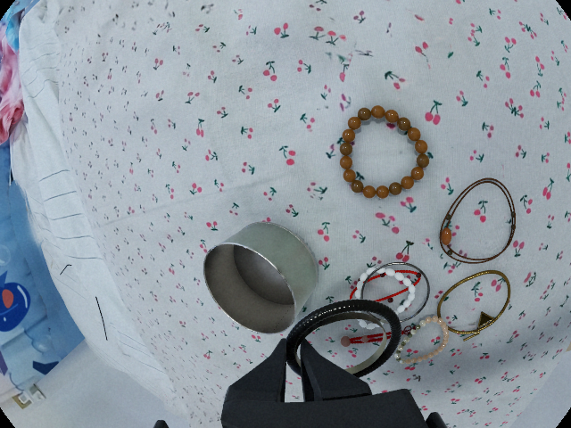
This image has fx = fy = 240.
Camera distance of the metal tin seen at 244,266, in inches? Its depth is about 10.2 in.
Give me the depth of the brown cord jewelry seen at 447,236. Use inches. Approximately 6.3 in.
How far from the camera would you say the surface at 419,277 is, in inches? Approximately 7.2 in.
